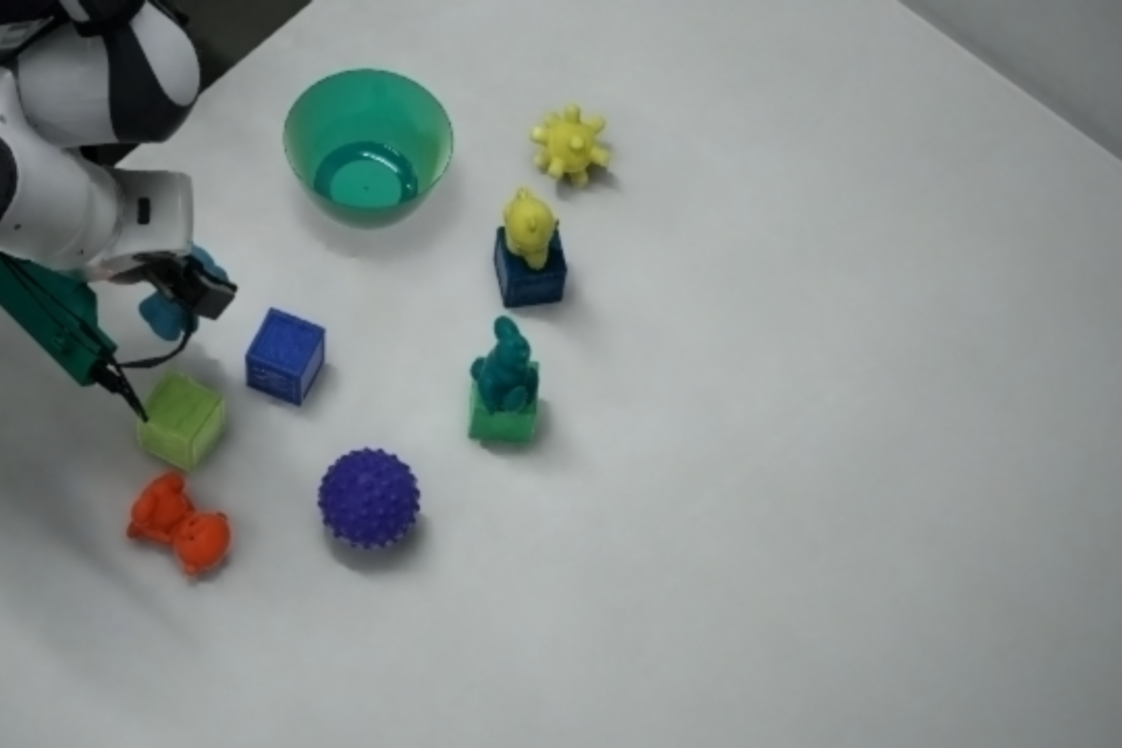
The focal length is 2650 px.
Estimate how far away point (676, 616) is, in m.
2.254
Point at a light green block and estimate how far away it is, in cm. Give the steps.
Location: (192, 424)
Endpoints: (162, 457), (200, 384)
Size in the image = √((200 - 162)² + (457 - 384)²) = 82 px
True size ≈ 7.3 cm
Depth = focal length · true size / size in the image = 2650 · 7.3 / 82 = 235.9 cm
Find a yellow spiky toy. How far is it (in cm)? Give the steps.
Location: (570, 146)
Endpoints: (548, 168), (600, 116)
Size in the image = √((600 - 548)² + (168 - 116)²) = 74 px
True size ≈ 7.2 cm
Depth = focal length · true size / size in the image = 2650 · 7.2 / 74 = 257.8 cm
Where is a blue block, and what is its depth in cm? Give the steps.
Location: (273, 368)
Endpoints: (270, 394), (300, 318)
Size in the image = √((300 - 270)² + (394 - 318)²) = 82 px
True size ≈ 7.4 cm
Depth = focal length · true size / size in the image = 2650 · 7.4 / 82 = 239.1 cm
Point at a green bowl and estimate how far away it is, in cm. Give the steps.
Location: (358, 134)
Endpoints: (309, 87), (425, 203)
Size in the image = √((425 - 309)² + (203 - 87)²) = 164 px
True size ≈ 15.3 cm
Depth = focal length · true size / size in the image = 2650 · 15.3 / 164 = 247.2 cm
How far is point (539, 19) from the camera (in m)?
2.556
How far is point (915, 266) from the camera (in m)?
2.451
